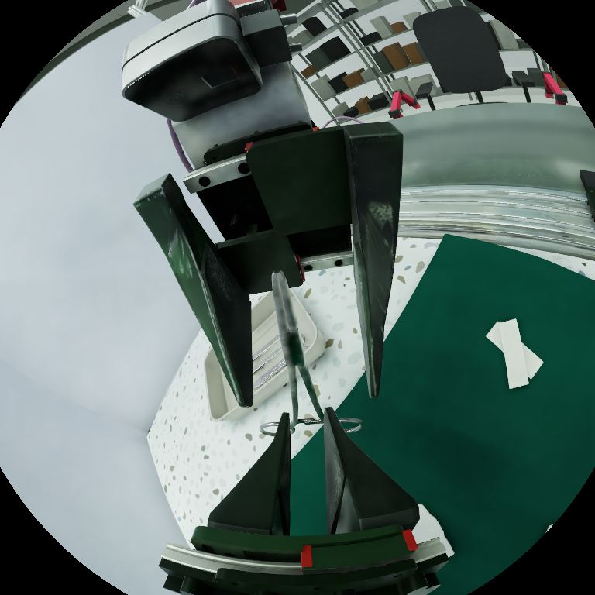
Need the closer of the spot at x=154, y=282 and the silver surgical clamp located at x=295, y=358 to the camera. The silver surgical clamp located at x=295, y=358, by the look of it.
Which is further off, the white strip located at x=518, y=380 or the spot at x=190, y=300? The white strip located at x=518, y=380 is further away.
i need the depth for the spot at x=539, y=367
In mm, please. 136mm or so.
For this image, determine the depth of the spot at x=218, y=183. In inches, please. It's roughly 3.8in from the lens.
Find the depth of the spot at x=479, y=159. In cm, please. It's 29.9cm away.
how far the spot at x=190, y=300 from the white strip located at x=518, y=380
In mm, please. 280mm
